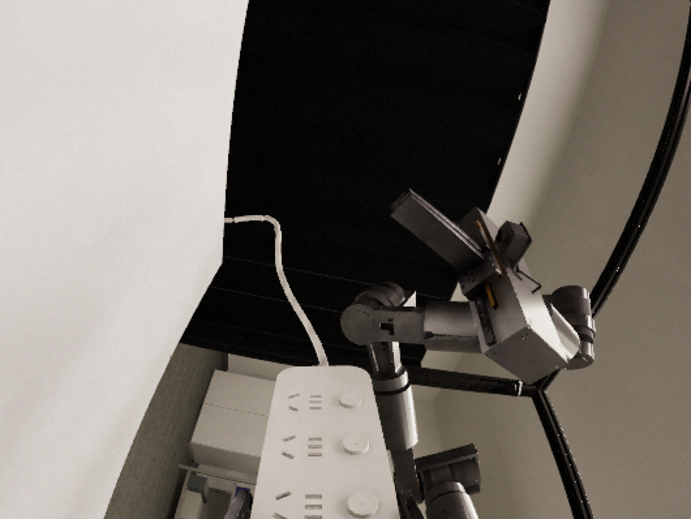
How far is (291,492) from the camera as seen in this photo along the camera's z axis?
14.2 centimetres

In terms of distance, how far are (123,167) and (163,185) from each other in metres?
0.07

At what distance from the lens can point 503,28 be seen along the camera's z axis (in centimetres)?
96.5

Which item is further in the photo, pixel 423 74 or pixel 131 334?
pixel 423 74

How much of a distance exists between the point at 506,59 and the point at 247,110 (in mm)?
900

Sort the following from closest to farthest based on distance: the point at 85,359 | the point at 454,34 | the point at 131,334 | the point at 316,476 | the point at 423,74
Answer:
the point at 316,476 < the point at 85,359 < the point at 131,334 < the point at 454,34 < the point at 423,74

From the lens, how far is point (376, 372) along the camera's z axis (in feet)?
1.96

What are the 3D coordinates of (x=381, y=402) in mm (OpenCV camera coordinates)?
(63, 242, 582)

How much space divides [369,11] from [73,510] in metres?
1.33

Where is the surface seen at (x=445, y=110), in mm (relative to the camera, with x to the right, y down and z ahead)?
(332, -498, 1107)

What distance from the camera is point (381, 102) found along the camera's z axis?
1.12m

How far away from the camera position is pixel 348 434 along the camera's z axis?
0.18 meters

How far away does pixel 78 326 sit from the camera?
171 mm

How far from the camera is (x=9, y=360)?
0.355 ft

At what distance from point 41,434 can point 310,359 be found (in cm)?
132.9

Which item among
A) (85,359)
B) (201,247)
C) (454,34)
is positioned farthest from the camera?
(454,34)

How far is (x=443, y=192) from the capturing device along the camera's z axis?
121.5 centimetres

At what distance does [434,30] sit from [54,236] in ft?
3.92

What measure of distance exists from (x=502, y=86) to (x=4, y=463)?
138.1 cm

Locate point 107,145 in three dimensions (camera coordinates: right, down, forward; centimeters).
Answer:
(-13.6, -7.0, 17.2)

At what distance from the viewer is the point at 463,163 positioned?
1.20 meters

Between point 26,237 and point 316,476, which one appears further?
point 316,476

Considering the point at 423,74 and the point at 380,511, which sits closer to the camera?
the point at 380,511
